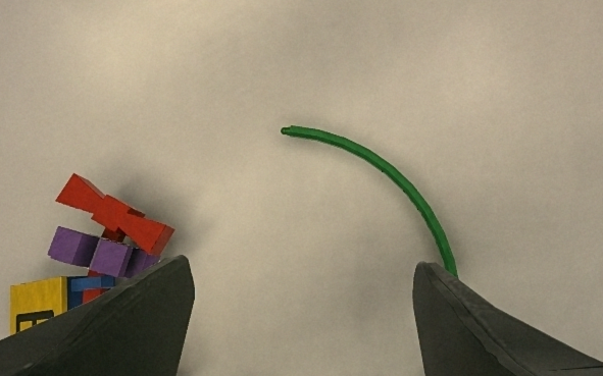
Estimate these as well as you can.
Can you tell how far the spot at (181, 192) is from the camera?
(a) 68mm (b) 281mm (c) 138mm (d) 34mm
b
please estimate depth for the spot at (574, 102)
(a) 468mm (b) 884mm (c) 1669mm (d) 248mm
d
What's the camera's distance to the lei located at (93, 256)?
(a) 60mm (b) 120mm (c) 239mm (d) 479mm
c
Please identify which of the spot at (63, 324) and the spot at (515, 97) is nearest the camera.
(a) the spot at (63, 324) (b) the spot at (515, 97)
a
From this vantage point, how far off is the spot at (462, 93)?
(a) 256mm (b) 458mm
a
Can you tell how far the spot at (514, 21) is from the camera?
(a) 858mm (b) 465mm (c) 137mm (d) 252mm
d
